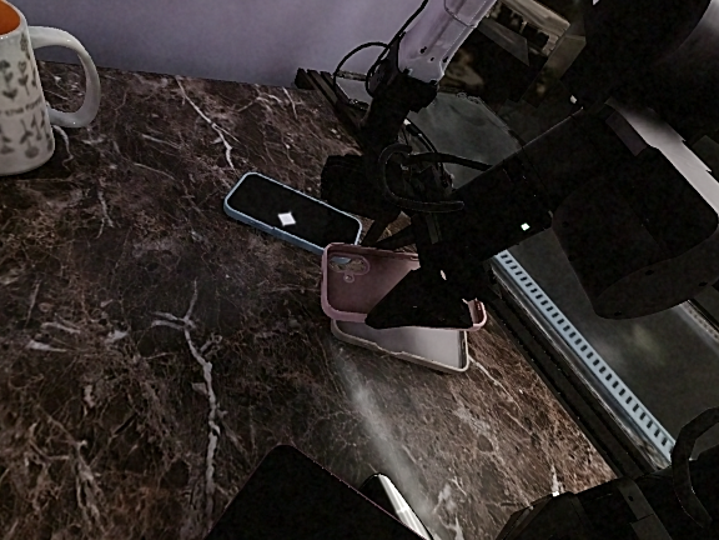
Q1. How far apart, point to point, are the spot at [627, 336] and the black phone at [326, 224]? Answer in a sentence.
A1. The 3D distance between the spot at [627, 336] and the black phone at [326, 224] comes to 48.1 cm.

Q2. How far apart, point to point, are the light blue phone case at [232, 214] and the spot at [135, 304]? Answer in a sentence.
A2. The 3D distance between the light blue phone case at [232, 214] and the spot at [135, 304] comes to 13.5 cm.

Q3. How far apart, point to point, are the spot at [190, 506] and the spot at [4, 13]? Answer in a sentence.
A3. The 3D distance between the spot at [190, 506] and the spot at [4, 13] comes to 39.9 cm.

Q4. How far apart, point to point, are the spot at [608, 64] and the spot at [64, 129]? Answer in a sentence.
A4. The 3D distance between the spot at [608, 64] and the spot at [64, 129] comes to 48.5 cm.

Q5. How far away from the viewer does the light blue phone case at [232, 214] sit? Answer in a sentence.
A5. The distance from the camera to the light blue phone case at [232, 214] is 39.6 cm.

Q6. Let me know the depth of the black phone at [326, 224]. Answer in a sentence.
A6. The black phone at [326, 224] has a depth from the camera of 43.4 cm.

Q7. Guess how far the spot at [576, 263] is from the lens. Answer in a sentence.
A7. The spot at [576, 263] appears at a camera distance of 19.3 cm.

